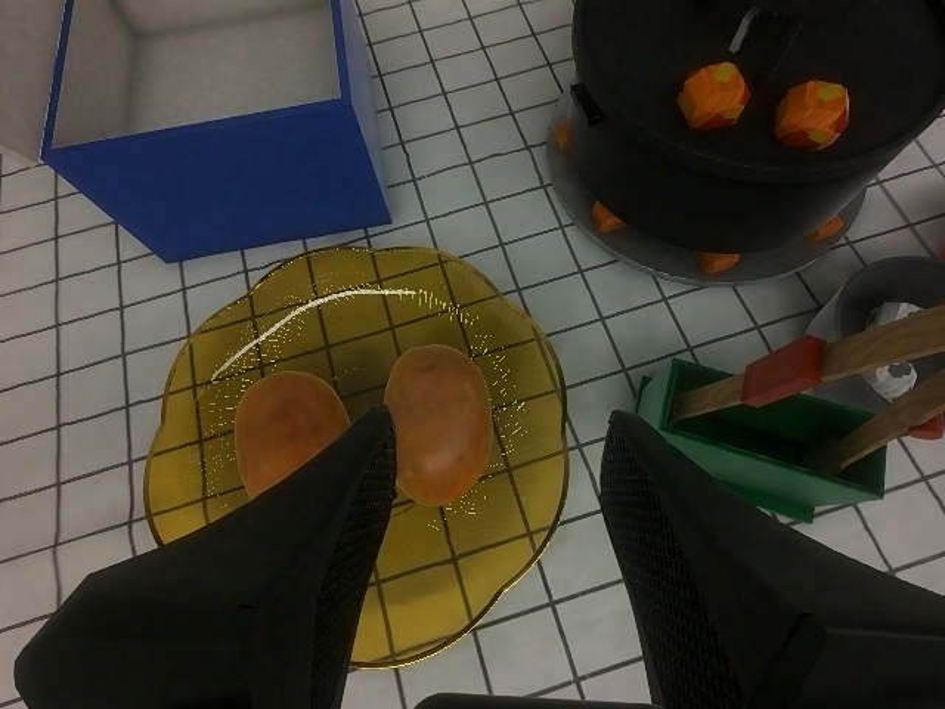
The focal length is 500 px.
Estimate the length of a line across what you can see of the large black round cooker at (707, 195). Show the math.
Real span ≈ 21.7 cm
Endpoints: (546, 155), (847, 230)
Span in the image = √((847 − 546)² + (230 − 155)²) = 310 px
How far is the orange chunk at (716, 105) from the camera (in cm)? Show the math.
Real span ≈ 3.3 cm
Endpoints: (701, 68), (725, 126)
Span in the image = √((725 − 701)² + (126 − 68)²) = 63 px
Distance from the camera = focal length × real span ÷ span in the image = 500 × 3.3 ÷ 63 = 26.2 cm
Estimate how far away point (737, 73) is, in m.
0.263
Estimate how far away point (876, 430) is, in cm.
22.1
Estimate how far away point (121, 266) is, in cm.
38.7
